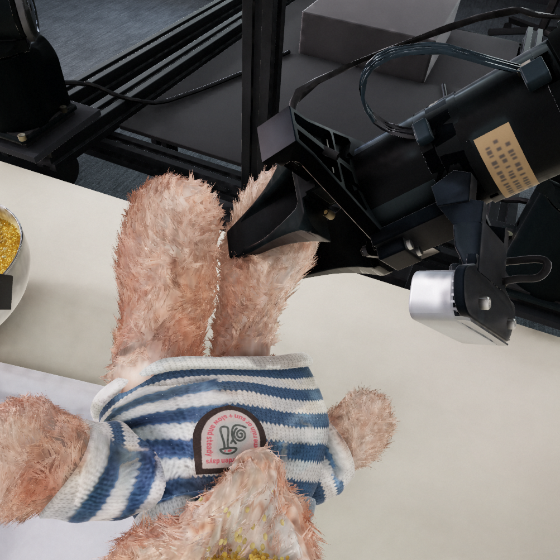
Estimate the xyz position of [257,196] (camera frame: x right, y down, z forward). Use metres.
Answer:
(-0.013, -0.050, 0.282)

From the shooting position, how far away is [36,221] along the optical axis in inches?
19.65

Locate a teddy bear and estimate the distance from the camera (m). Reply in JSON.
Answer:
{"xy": [262, 480], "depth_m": 0.195}

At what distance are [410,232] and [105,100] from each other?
0.557 m

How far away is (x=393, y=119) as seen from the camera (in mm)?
707

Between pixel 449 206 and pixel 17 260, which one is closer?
pixel 449 206

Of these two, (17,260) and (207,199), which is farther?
(17,260)

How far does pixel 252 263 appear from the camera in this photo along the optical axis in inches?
11.04

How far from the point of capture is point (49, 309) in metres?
0.423

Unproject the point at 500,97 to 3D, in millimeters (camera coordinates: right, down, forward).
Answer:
(95, -79, 203)

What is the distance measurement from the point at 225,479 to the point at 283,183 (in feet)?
0.502

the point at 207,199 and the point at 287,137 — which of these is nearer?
the point at 287,137

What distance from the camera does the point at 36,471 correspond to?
0.189 meters

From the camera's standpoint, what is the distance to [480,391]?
0.393 meters

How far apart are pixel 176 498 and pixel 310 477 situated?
0.066m

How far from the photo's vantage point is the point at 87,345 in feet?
1.310

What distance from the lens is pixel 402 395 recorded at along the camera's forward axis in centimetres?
38.6

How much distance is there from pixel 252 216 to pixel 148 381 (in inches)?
4.33
